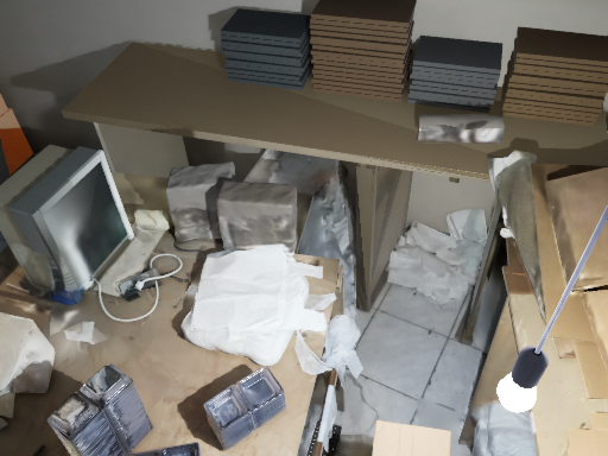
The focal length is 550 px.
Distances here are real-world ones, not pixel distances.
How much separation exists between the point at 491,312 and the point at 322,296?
1265 mm

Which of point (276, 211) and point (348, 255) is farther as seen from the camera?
point (348, 255)

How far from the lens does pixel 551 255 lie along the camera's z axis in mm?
1863

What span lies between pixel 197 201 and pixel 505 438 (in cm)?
157.9

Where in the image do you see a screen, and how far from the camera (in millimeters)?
(68,236), 1879 millimeters

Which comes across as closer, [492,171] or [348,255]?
[492,171]

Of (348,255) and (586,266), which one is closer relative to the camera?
(586,266)

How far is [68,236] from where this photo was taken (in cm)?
187.9

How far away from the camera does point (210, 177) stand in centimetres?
200.0

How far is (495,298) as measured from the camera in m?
2.731

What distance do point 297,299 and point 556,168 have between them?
46.10 inches

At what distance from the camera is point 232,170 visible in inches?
80.08

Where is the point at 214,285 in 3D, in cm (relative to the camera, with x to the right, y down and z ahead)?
(-31.6, 20.3, 192.9)

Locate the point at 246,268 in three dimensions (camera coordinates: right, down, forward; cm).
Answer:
(-20.7, 14.8, 197.2)

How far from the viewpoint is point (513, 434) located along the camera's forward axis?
2.277m

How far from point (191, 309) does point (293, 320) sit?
36.1cm

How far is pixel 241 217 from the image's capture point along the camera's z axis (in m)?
1.927

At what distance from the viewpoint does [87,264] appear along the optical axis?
6.548 ft
